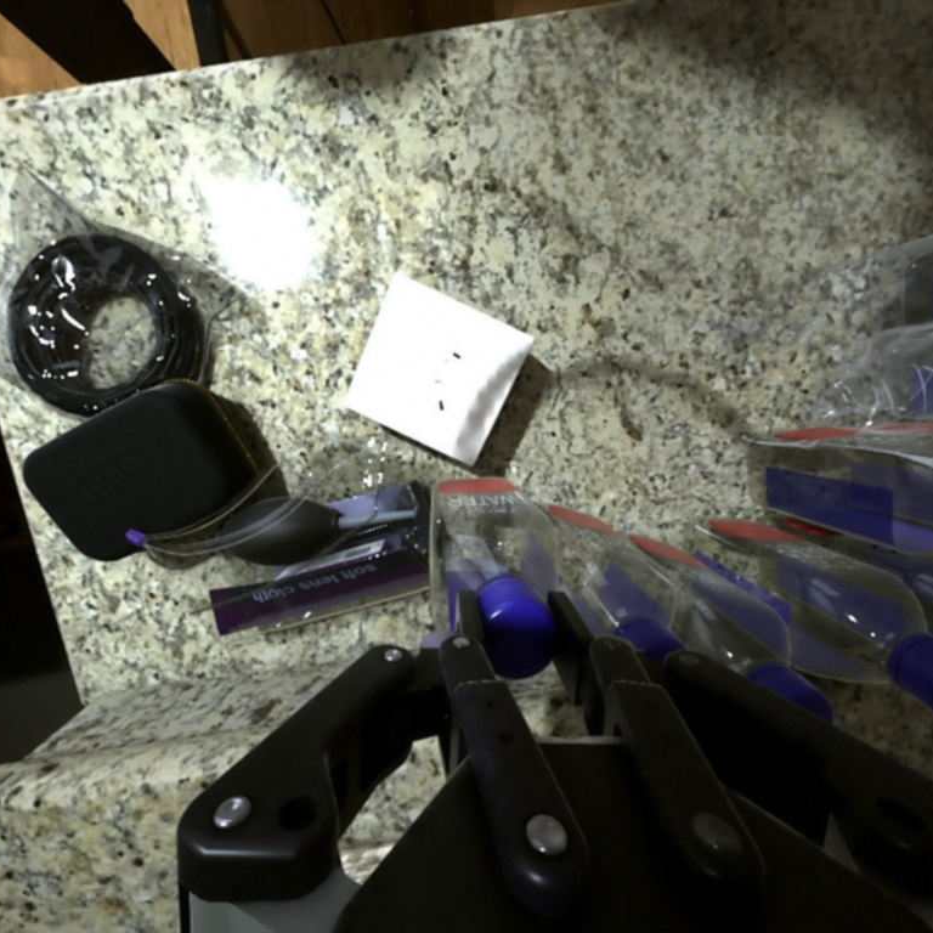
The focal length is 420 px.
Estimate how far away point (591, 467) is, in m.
0.350
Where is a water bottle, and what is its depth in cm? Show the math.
Position in the image: (864, 501)
Opposite edges: (900, 552), (908, 434)
Size in pixels = √((908 - 900)² + (552 - 434)²) = 118 px
Actual size ≈ 7.0 cm
Distance from the camera = focal length · actual size / size in pixels = 420 · 7.0 / 118 = 24.9 cm
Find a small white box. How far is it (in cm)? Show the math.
Position in the image: (435, 357)
Opposite edges: (368, 338), (503, 402)
Size in pixels = √((503 - 368)² + (402 - 338)²) = 149 px
Actual size ≈ 10.4 cm
Distance from the camera = focal length · actual size / size in pixels = 420 · 10.4 / 149 = 29.3 cm
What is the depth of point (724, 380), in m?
0.341
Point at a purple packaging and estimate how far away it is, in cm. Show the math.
Position in the image: (287, 552)
Opposite edges: (159, 570), (415, 499)
Size in pixels = √((415 - 159)² + (570 - 499)²) = 266 px
Actual size ≈ 18.4 cm
Distance from the camera = focal length · actual size / size in pixels = 420 · 18.4 / 266 = 29.1 cm
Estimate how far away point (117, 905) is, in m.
0.269
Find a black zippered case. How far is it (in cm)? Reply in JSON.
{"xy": [88, 476], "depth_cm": 28.5}
